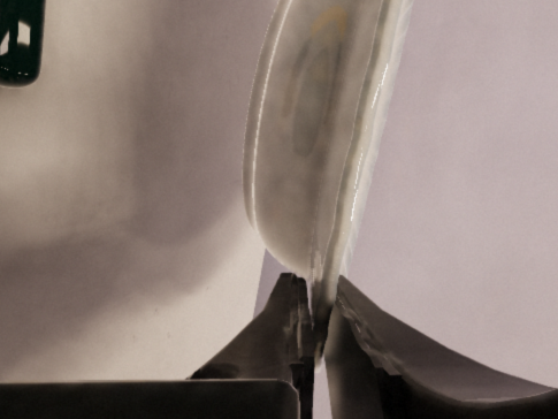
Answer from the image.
Question: camera to the white plate at (x=323, y=91) distance pls
Give it in inches. No need to be exact.
Answer: 4 inches

Question: Is the spot at pixel (x=150, y=289) or is the spot at pixel (x=391, y=144) the farther one from the camera?
Answer: the spot at pixel (x=391, y=144)

Question: How far into the scene is the spot at pixel (x=539, y=227), counting from the camera, in inches? No need to be exact.
Answer: 15 inches

Question: Tell me whether the spot at pixel (x=373, y=333) is closer to the camera than the spot at pixel (x=423, y=138). Reply YES or NO.
Answer: YES

Question: Measure the straight-line distance from the white plate at (x=323, y=91) to the spot at pixel (x=539, y=227). Give it in inches. No need to be exact.
Answer: 14 inches

